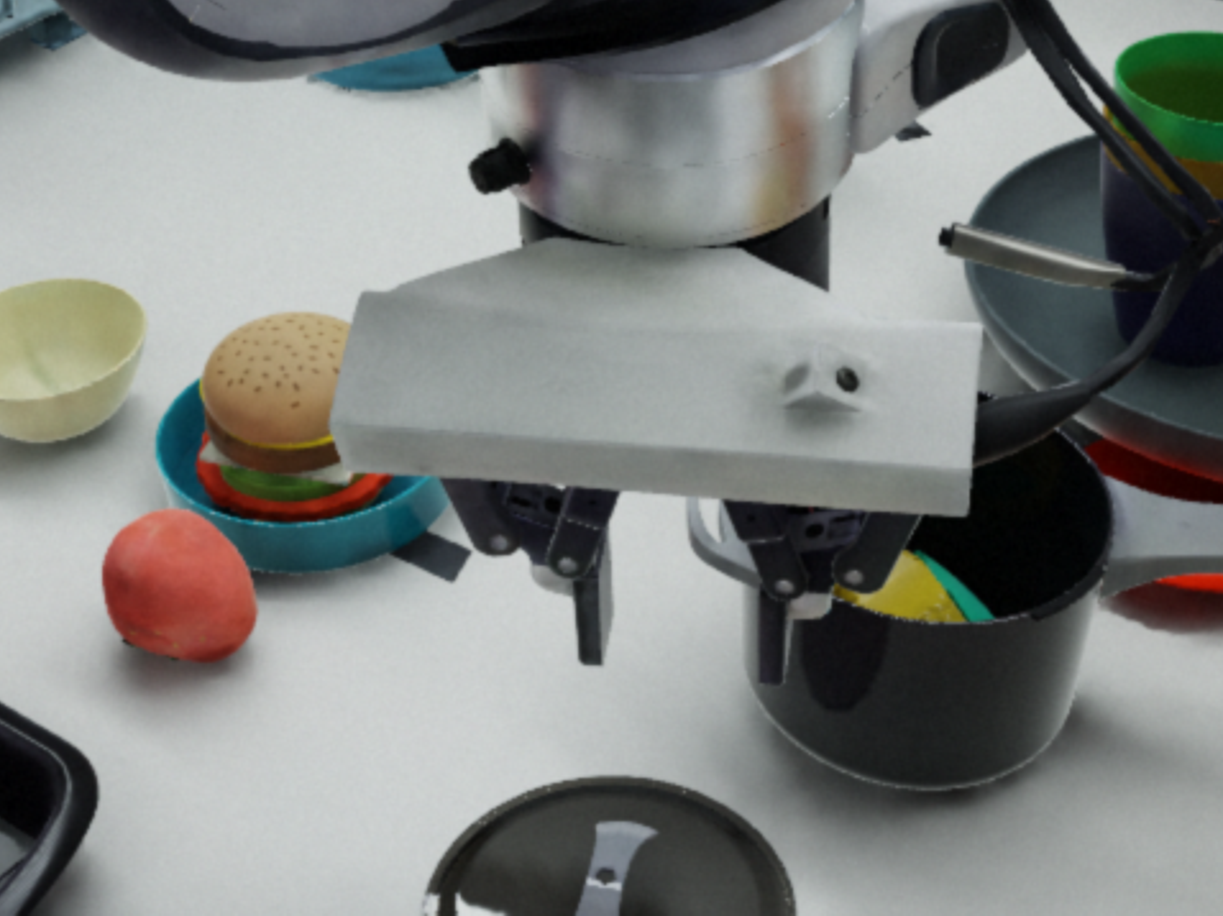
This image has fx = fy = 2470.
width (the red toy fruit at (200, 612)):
0.051 metres.
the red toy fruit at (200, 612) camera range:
0.826 metres.
